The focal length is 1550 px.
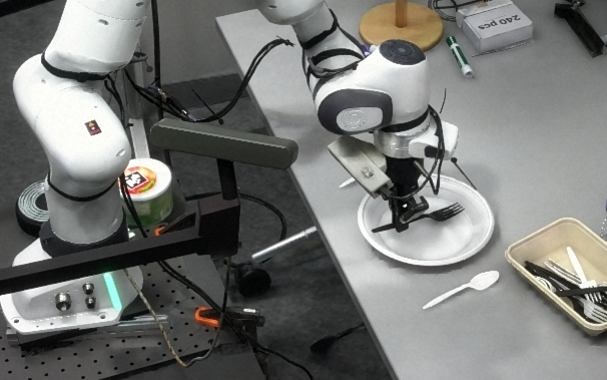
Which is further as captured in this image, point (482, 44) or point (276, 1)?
point (482, 44)

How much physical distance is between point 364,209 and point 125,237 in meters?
0.441

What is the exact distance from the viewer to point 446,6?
3073 mm

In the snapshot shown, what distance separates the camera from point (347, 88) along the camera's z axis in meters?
2.315

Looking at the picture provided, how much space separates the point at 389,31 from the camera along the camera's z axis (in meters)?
2.994

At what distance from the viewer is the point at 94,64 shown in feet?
6.985

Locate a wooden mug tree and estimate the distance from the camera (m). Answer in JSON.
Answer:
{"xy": [422, 28], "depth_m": 2.999}

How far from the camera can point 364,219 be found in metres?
2.575

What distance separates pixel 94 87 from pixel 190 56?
1.598 m

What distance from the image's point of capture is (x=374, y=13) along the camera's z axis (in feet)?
9.977

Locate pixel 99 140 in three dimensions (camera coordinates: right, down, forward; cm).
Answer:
(-27.9, -6.7, 212.4)

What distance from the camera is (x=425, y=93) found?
2348 millimetres

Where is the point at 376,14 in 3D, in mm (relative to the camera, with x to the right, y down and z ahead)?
(142, -343, 3038)

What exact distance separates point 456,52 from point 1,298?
1013mm

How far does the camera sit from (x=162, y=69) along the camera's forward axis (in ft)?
12.492

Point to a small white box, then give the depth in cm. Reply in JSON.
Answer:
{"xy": [500, 32], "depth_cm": 295.0}

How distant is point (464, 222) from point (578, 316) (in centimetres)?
31.1

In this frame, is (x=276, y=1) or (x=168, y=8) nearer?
(x=276, y=1)

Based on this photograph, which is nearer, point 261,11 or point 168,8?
point 261,11
